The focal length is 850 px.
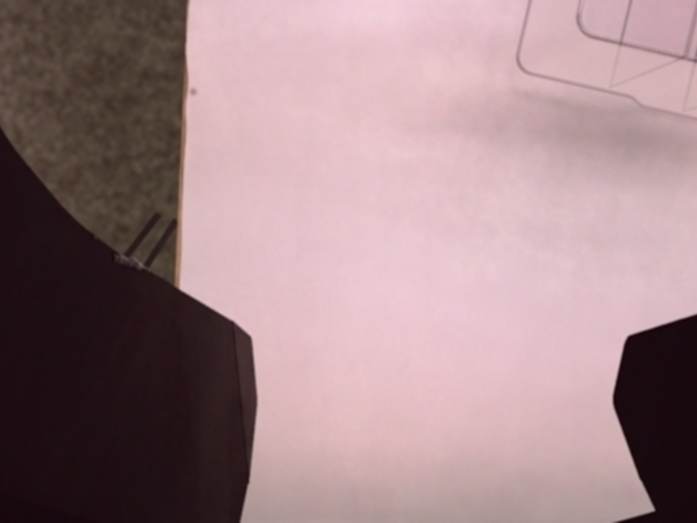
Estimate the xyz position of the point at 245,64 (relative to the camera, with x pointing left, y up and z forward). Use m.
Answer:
(0.048, 0.092, 0.399)

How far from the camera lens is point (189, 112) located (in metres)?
0.40

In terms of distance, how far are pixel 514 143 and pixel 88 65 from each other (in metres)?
0.73

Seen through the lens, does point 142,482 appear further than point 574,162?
No

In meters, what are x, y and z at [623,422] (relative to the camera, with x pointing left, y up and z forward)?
(-0.036, -0.021, 0.112)

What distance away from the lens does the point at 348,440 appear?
0.41m

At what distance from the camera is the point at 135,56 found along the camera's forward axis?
1.00 meters

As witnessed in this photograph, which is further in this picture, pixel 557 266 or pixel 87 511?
pixel 557 266

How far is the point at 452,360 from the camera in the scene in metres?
0.41

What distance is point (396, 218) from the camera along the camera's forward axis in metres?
0.41

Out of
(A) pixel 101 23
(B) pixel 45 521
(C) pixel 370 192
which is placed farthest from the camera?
(A) pixel 101 23

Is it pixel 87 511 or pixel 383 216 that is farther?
pixel 383 216

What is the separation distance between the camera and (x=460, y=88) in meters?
0.40

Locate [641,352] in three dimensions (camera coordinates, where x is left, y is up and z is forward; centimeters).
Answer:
(-3.7, -1.1, 10.6)

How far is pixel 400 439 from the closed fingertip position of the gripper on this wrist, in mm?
315

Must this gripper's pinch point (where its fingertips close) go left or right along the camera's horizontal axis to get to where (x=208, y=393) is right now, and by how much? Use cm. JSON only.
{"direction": "left", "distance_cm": 2.5}

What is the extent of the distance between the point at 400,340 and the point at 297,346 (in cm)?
5.0

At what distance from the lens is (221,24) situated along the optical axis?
0.40 meters

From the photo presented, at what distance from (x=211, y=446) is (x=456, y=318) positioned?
1.096ft

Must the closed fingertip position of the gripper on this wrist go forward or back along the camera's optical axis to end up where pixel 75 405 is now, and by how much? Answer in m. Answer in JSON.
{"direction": "back", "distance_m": 0.063}

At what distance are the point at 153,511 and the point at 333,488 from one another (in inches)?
14.37

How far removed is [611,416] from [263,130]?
21.9 cm

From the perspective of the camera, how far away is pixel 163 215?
1.02m

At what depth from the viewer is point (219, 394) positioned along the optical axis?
0.285ft

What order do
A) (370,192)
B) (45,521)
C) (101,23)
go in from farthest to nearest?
(101,23) → (370,192) → (45,521)

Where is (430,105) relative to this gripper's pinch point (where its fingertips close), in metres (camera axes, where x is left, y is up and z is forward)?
(-0.027, 0.082, 0.291)

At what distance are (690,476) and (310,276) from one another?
32.1 centimetres
